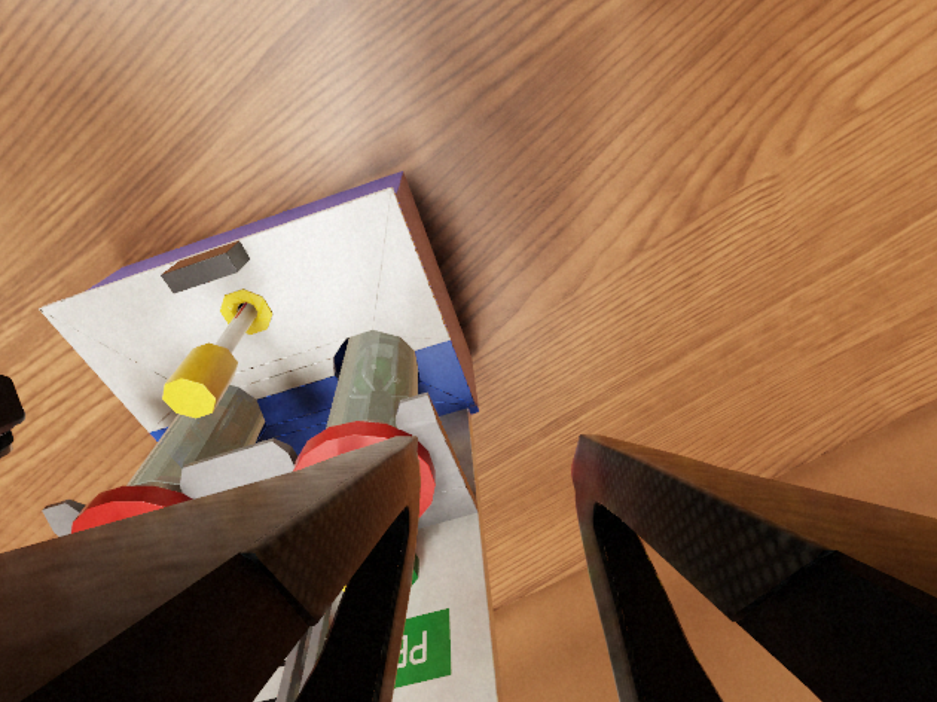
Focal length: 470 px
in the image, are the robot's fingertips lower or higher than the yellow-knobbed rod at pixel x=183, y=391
The robot's fingertips are lower in the image.
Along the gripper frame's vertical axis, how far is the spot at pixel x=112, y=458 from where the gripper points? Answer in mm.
The gripper should go 127 millimeters down.
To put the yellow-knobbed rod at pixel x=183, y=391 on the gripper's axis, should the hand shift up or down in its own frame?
Shift down.
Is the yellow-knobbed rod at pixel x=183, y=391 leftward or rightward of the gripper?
It's left for the yellow-knobbed rod at pixel x=183, y=391.
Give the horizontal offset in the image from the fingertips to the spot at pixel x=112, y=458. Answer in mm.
Just about 265 millimeters to the left.
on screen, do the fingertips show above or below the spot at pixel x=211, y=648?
In the shot, the fingertips are above the spot at pixel x=211, y=648.
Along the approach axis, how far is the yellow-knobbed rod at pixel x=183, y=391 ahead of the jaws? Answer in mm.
Approximately 77 millimeters.
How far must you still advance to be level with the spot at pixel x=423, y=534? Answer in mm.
Looks like 87 millimeters.
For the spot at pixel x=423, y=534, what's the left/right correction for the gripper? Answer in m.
Approximately 0.025 meters to the left.
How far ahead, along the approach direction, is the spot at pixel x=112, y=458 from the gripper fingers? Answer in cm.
Looks like 22.2 centimeters.
